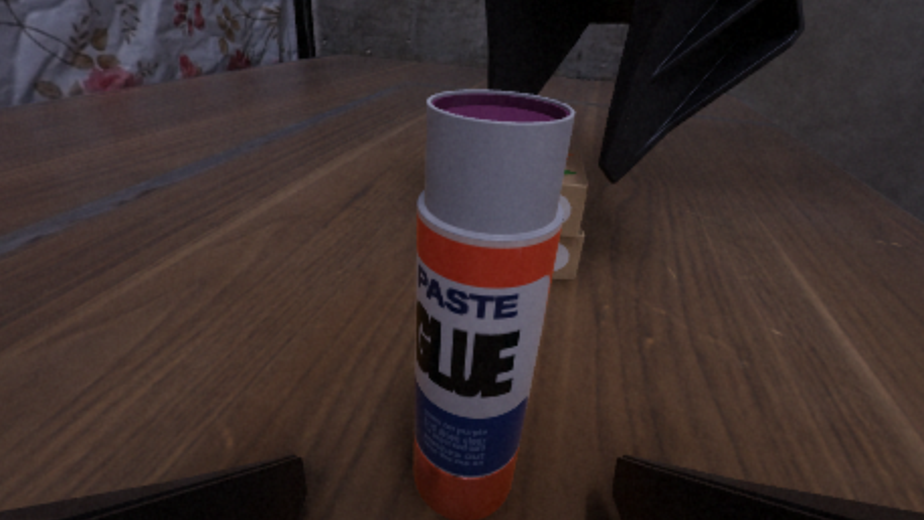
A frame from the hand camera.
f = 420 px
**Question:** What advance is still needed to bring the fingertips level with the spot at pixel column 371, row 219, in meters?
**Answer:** About 0.149 meters.

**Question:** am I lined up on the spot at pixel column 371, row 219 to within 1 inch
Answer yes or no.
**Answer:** No.

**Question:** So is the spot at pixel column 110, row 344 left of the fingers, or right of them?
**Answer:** Left!

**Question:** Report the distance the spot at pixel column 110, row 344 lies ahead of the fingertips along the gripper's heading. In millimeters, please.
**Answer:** I'd say 49 millimeters.

